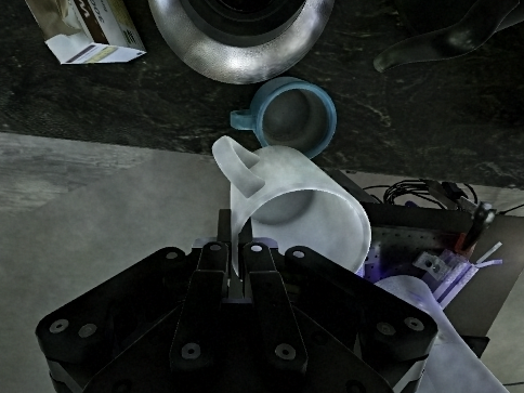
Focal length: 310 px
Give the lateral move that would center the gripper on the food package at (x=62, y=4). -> 0.108 m left
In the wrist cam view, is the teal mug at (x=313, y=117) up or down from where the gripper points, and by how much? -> 0.027 m up
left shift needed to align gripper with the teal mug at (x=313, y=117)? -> no
